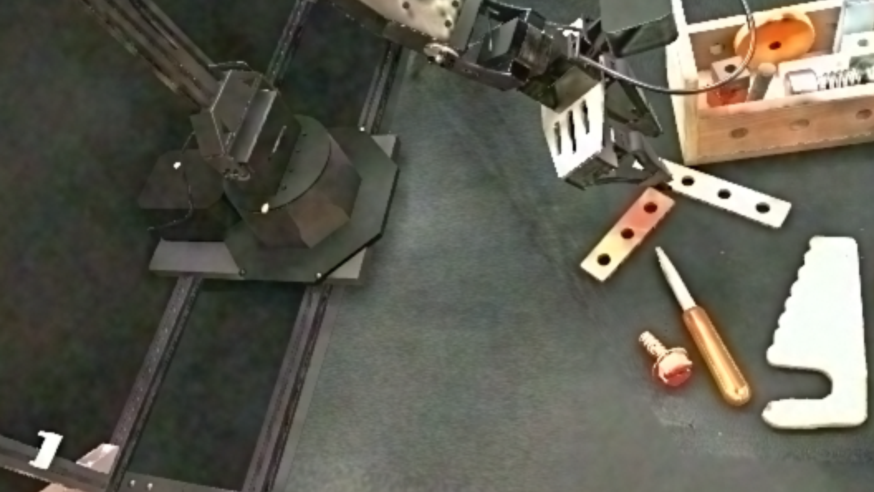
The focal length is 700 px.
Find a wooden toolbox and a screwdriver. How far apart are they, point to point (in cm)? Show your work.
Wooden toolbox: at (816, 121), depth ≈ 64.5 cm
Screwdriver: at (710, 342), depth ≈ 58.7 cm
Gap in the image plane ≈ 22.4 cm
Depth gap = 64.5 − 58.7 = 5.8 cm
Straight-line distance = √(gap in the image plane² + depth gap²) = √(22.4² + 5.8²) = 23.1 cm
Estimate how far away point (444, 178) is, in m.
0.80
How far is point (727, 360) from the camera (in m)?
0.57
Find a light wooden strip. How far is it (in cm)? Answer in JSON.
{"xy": [701, 189], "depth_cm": 68.4}
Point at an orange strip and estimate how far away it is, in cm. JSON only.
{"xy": [609, 247], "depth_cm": 67.8}
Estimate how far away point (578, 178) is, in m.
0.53
